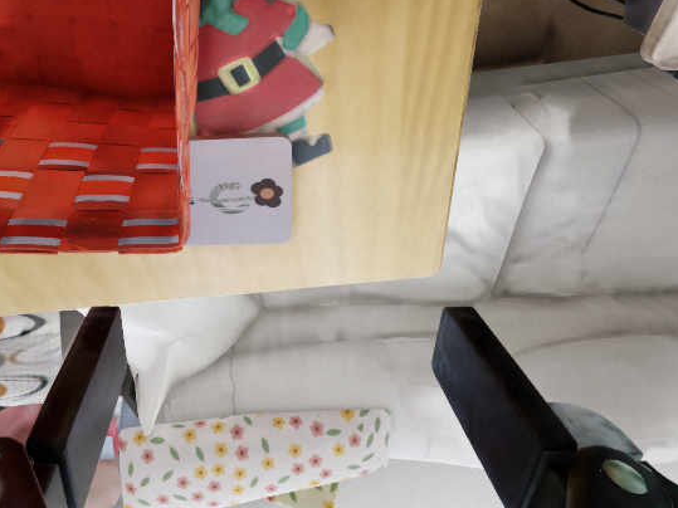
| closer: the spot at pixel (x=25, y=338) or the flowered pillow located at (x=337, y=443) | the spot at pixel (x=25, y=338) |
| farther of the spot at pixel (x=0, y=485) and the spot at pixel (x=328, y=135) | the spot at pixel (x=328, y=135) |
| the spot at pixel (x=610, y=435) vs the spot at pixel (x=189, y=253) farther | the spot at pixel (x=189, y=253) |
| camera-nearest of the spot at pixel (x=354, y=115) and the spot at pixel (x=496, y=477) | the spot at pixel (x=496, y=477) |
